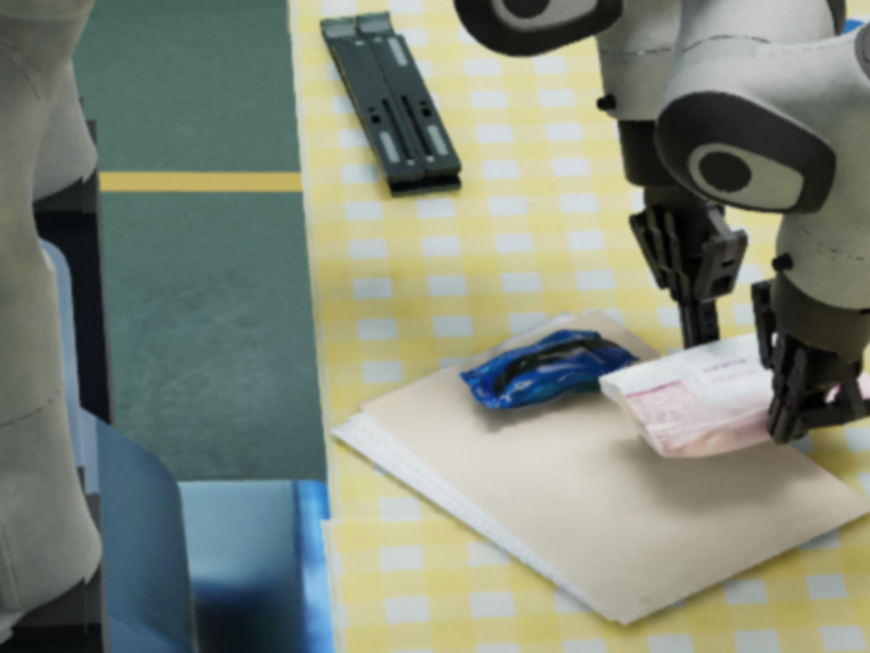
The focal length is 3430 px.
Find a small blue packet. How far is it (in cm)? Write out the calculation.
Location: (511, 381)
Opposite edges: (469, 386), (626, 349)
Span in the image = sqrt((626 - 469)**2 + (386 - 349)**2) = 161 px
True span ~ 11.5 cm
Distance = focal length * true span / span in the image = 3430 * 11.5 / 161 = 245.0 cm
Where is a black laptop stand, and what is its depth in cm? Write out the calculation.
Location: (405, 147)
Opposite edges: (357, 118), (427, 88)
Span in the image = sqrt((427 - 357)**2 + (118 - 88)**2) = 76 px
True span ~ 6.1 cm
Distance = focal length * true span / span in the image = 3430 * 6.1 / 76 = 275.3 cm
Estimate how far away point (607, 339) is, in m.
2.401
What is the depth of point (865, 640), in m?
2.178
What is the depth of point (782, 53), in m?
2.034
